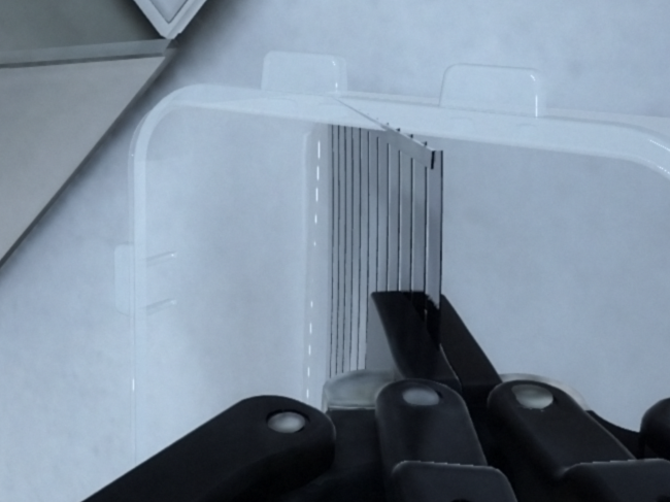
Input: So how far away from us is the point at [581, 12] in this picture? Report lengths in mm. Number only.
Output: 224
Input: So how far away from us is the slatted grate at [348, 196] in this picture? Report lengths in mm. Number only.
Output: 210
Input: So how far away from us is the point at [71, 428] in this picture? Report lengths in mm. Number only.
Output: 343
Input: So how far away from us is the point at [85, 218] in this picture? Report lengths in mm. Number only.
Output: 316
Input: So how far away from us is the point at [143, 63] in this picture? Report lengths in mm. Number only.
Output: 261
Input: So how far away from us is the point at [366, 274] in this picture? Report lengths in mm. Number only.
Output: 194
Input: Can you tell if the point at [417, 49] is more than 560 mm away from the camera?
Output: no
